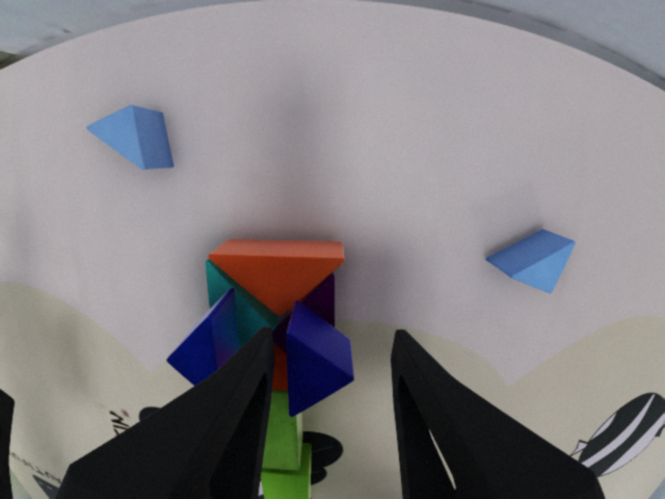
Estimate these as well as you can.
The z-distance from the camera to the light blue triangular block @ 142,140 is 115 millimeters.
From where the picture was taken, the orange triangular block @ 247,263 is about 125 millimeters away.
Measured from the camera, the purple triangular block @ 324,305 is 129 millimeters away.
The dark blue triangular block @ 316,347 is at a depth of 106 millimeters.
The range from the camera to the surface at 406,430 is 85 millimeters.
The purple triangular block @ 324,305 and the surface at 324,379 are 32 millimeters apart.
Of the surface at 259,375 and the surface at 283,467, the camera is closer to the surface at 259,375.
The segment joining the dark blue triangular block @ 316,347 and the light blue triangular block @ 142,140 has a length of 105 millimeters.
